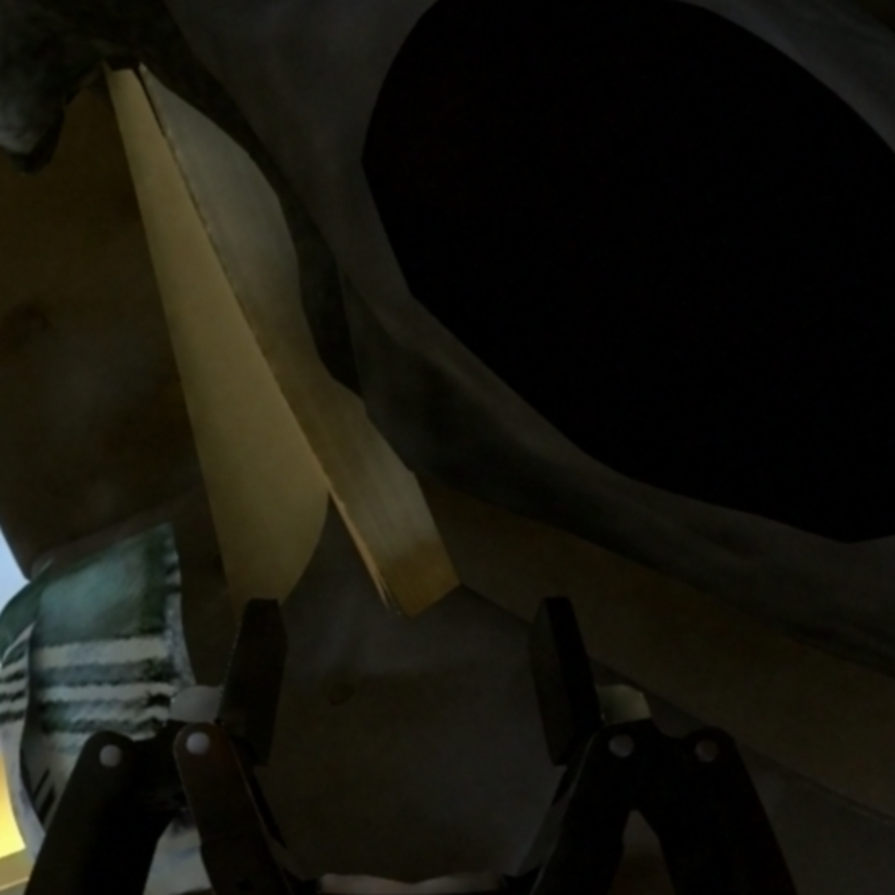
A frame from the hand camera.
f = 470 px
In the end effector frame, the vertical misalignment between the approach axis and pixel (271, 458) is 1.2 cm up.
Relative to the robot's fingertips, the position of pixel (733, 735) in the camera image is lower.
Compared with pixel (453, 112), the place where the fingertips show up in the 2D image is lower.
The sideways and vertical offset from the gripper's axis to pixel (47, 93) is 7.6 cm to the left and 13.3 cm up.
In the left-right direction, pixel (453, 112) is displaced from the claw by 2.3 cm to the right.
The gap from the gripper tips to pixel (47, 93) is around 15.3 cm.
